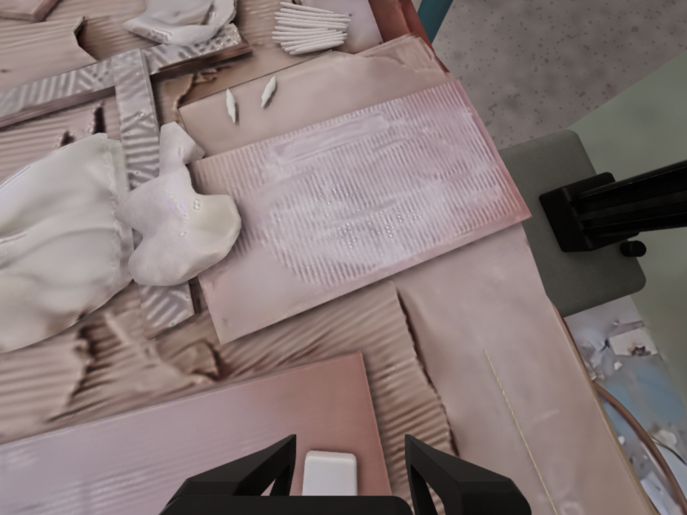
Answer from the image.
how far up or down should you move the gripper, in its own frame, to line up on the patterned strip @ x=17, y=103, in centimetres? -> Up by 25.8 centimetres
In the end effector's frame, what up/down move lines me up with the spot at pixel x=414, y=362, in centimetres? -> Up by 1.3 centimetres
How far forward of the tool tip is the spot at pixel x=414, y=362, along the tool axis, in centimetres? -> 8.7 centimetres
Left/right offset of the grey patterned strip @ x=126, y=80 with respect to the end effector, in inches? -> Left by 8.9 inches
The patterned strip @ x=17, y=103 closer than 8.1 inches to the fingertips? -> No
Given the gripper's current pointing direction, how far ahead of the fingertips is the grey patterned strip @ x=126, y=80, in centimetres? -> 8.5 centimetres
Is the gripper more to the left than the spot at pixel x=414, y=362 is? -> Yes
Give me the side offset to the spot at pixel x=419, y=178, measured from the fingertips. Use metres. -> Right by 0.065 metres
